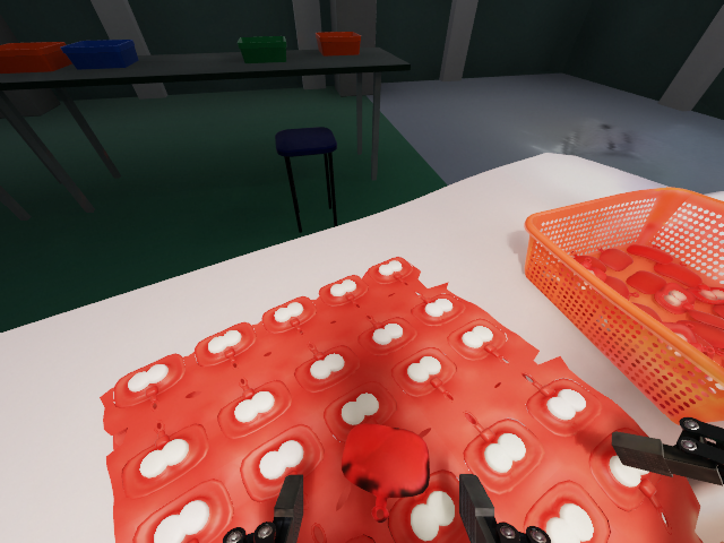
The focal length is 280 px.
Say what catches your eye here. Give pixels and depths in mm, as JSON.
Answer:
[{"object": "orange basket", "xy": [674, 200], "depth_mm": 423}]

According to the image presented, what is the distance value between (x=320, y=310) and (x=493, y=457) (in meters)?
0.173

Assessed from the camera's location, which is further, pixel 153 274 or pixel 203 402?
pixel 153 274

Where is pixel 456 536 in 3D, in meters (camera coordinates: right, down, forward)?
(0.052, 0.145, 0.153)

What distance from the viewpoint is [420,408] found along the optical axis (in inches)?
7.94

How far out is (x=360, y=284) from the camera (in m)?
0.296

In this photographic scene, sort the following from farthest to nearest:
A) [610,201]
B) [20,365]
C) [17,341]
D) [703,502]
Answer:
[610,201], [17,341], [20,365], [703,502]

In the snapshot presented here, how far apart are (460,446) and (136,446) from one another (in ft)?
0.714

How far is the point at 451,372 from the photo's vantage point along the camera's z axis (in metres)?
0.222

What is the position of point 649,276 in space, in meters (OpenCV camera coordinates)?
(0.406, 0.007, 0.396)

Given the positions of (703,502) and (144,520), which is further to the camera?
(703,502)

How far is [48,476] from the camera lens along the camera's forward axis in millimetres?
247

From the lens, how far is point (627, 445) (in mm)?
138

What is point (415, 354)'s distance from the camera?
23.4 cm

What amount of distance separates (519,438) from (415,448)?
69 mm

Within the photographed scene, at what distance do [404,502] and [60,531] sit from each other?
0.910 ft

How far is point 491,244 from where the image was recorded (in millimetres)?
469

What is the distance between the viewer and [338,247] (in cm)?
46.5
